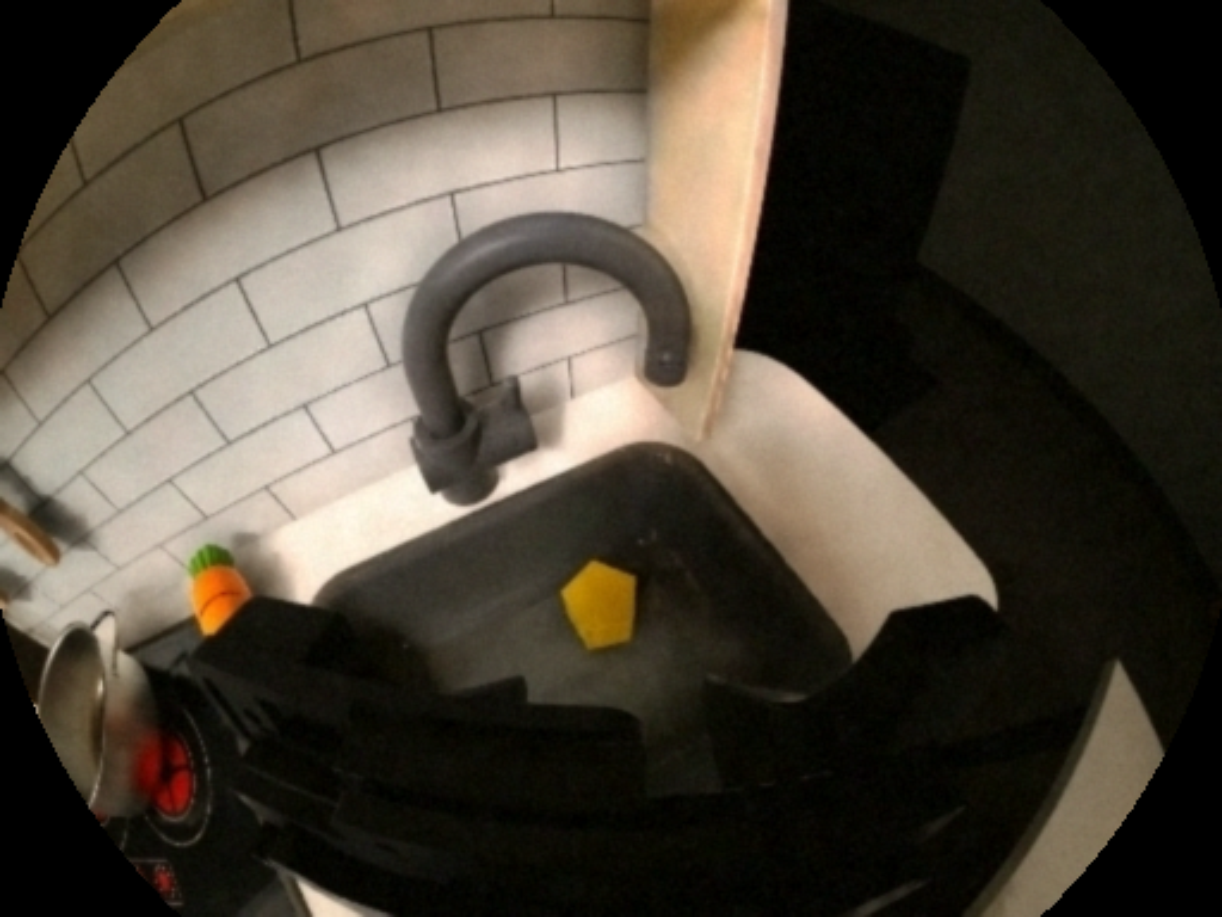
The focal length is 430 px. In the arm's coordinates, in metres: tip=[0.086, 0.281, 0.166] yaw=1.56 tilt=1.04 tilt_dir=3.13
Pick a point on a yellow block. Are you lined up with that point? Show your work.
Yellow block: at (588, 605)
Going straight down, the gripper lands at: (613, 709)
Offset right in the image: about -0.014 m
Offset up in the image: about 0.049 m
Image right, in the arm's axes = (cos(yaw), sin(yaw)) = (cos(1.56), sin(1.56)) = (0.011, 1.000)
Image up, in the arm's axes = (-sin(yaw), cos(yaw)) = (-1.000, 0.011)
Move = offset right * image right + offset up * image up = -0.014 * (0.011, 1.000) + 0.049 * (-1.000, 0.011) = (-0.049, -0.013) m
Target = tip + move = (0.086, 0.281) + (-0.049, -0.013) = (0.037, 0.268) m
Distance to move = sqrt((-0.049)^2 + (-0.013)^2) = 0.051 m
Lined up (within 0.02 m)? 0.051 >= 0.02, so no
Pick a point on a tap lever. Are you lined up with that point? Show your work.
Tap lever: at (514, 416)
Going straight down, the gripper lands at: (613, 709)
Offset right in the image: about -0.050 m
Offset up in the image: about 0.124 m
Image right, in the arm's axes = (cos(yaw), sin(yaw)) = (cos(1.56), sin(1.56)) = (0.011, 1.000)
Image up, in the arm's axes = (-sin(yaw), cos(yaw)) = (-1.000, 0.011)
Move = offset right * image right + offset up * image up = -0.050 * (0.011, 1.000) + 0.124 * (-1.000, 0.011) = (-0.125, -0.049) m
Target = tip + move = (0.086, 0.281) + (-0.125, -0.049) = (-0.039, 0.232) m
Distance to move = sqrt((-0.125)^2 + (-0.049)^2) = 0.134 m
Lined up (within 0.02 m)? 0.134 >= 0.02, so no
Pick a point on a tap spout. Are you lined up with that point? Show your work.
Tap spout: at (624, 251)
Going straight down, the gripper lands at: (613, 709)
Offset right in the image: about 0.003 m
Offset up in the image: about 0.121 m
Image right, in the arm's axes = (cos(yaw), sin(yaw)) = (cos(1.56), sin(1.56)) = (0.011, 1.000)
Image up, in the arm's axes = (-sin(yaw), cos(yaw)) = (-1.000, 0.011)
Move = offset right * image right + offset up * image up = 0.003 * (0.011, 1.000) + 0.121 * (-1.000, 0.011) = (-0.121, 0.004) m
Target = tip + move = (0.086, 0.281) + (-0.121, 0.004) = (-0.035, 0.285) m
Distance to move = sqrt((-0.121)^2 + 0.004^2) = 0.121 m
Lined up (within 0.02 m)? 0.121 >= 0.02, so no
